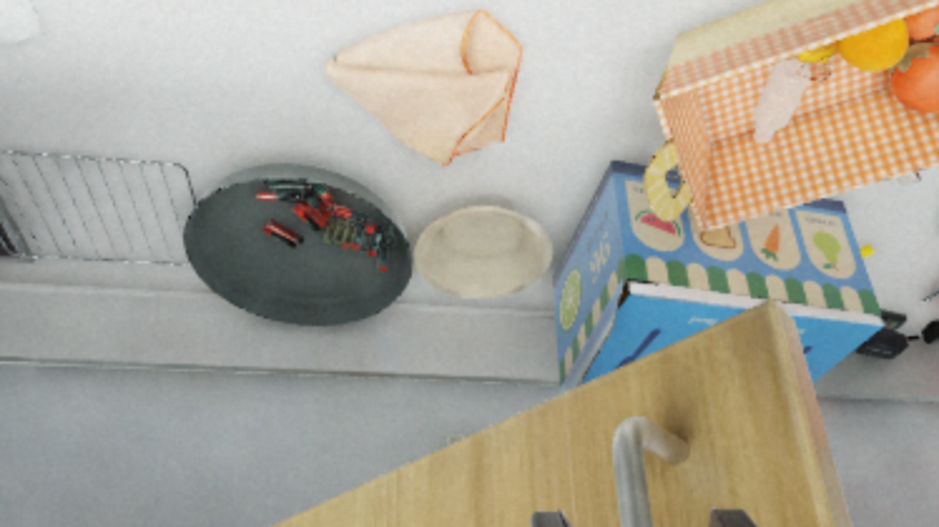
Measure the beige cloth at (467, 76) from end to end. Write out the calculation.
Actual span ≈ 15.5 cm
Endpoints: (373, 115), (521, 55)
Apparent span = √((521 − 373)² + (115 − 55)²) = 160 px
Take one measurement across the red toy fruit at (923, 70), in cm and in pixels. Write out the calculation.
Actual span ≈ 5.8 cm
Endpoints: (923, 42), (923, 112)
Apparent span = 112 − 42 = 70 px
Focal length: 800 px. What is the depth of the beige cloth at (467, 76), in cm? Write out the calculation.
Distance from the camera = focal length × actual span / apparent span = 800 × 15.5 / 160 = 77.5 cm
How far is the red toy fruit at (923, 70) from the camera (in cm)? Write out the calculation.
Distance from the camera = focal length × actual span / apparent span = 800 × 5.8 / 70 = 66.3 cm
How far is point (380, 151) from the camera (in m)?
0.825
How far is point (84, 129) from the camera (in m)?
0.790
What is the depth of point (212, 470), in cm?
91.3
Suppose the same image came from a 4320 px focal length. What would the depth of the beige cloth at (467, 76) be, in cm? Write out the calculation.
Distance from the camera = focal length × actual span / apparent span = 4320 × 15.5 / 160 = 418.5 cm
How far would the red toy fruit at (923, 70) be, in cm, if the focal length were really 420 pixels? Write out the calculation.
Distance from the camera = focal length × actual span / apparent span = 420 × 5.8 / 70 = 34.8 cm
